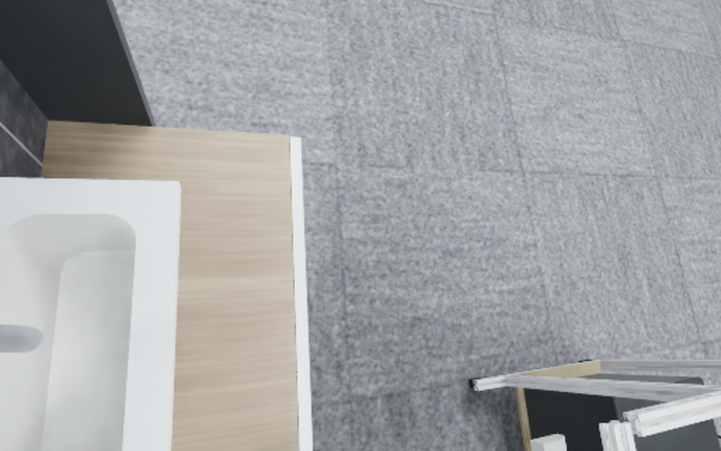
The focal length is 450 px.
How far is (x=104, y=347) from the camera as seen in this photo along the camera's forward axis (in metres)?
0.411

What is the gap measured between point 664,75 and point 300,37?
1.235 metres

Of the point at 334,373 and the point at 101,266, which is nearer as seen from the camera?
the point at 101,266

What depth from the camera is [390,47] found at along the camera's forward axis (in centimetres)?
116.5

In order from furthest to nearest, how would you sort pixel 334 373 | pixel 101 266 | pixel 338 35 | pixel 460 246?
pixel 338 35 > pixel 460 246 > pixel 334 373 > pixel 101 266

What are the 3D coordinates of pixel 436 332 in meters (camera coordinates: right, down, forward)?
(0.180, 0.230, 0.997)

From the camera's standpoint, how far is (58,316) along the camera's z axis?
41.0 cm

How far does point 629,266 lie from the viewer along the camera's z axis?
1.165 metres

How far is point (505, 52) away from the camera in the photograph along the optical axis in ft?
4.127

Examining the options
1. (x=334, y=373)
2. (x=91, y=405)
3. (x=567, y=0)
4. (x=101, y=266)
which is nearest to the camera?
(x=91, y=405)

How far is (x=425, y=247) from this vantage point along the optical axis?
104.3cm

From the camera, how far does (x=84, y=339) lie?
1.345 ft

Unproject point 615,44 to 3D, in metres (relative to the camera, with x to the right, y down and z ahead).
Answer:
(0.868, -0.618, 1.388)

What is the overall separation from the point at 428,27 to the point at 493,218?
558 millimetres

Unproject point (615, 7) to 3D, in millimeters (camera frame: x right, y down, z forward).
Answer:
(902, -770, 1437)

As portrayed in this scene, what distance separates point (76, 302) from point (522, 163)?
3.400ft

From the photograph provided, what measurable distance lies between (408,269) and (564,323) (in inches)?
16.78

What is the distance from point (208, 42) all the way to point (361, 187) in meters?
0.461

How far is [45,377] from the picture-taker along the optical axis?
39.2cm

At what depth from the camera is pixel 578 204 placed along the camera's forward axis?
1.179m

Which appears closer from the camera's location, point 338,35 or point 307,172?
point 307,172

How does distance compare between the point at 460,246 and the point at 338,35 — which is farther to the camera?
the point at 338,35

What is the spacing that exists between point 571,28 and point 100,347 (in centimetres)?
149.6
